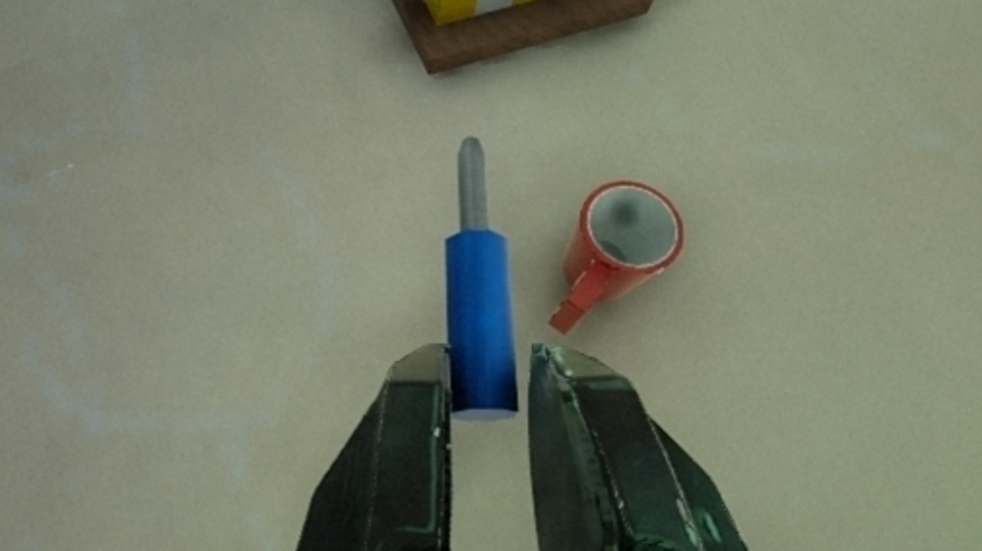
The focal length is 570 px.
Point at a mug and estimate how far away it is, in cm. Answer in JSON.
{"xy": [602, 243], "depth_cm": 17.6}
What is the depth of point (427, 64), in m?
0.193
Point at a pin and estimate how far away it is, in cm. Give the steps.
Pixel: (476, 297)
Opposite edges: (446, 280), (510, 276)
Size in pixels = √((510 − 446)² + (280 − 276)²) = 64 px
Physical size ≈ 1.2 cm
Depth = focal length × physical size ÷ size in pixels = 570 × 1.2 ÷ 64 = 10.7 cm
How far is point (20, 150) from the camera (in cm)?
18.1
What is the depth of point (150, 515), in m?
0.147
